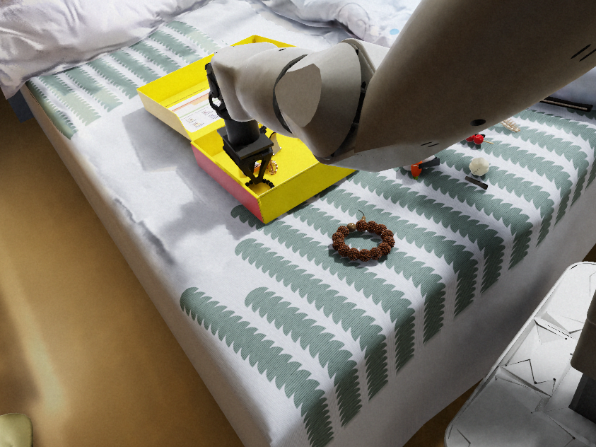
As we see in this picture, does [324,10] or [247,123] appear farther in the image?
[324,10]

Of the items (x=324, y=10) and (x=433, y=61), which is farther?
(x=324, y=10)

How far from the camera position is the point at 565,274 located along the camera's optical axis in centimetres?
108.9

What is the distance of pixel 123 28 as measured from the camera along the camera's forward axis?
1.549 metres

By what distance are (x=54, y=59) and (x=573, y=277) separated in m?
1.374

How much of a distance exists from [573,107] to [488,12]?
0.907m

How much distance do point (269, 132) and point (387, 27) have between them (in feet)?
1.346

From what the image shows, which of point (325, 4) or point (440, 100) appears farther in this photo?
point (325, 4)

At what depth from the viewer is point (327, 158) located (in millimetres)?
536

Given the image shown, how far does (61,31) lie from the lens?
150.2 cm

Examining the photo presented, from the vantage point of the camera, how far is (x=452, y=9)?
35.2 cm

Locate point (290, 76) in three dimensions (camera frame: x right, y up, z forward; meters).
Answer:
(-0.008, 0.145, 0.558)

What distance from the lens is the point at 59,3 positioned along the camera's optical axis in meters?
1.495

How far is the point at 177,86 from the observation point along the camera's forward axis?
1.357 meters

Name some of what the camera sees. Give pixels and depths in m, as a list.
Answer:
- brown beaded bracelet [339,237]: 0.933 m

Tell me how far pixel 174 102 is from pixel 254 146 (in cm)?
43.0

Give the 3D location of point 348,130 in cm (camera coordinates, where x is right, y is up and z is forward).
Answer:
(4.3, 8.1, 49.3)

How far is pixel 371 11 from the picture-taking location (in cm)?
138.2
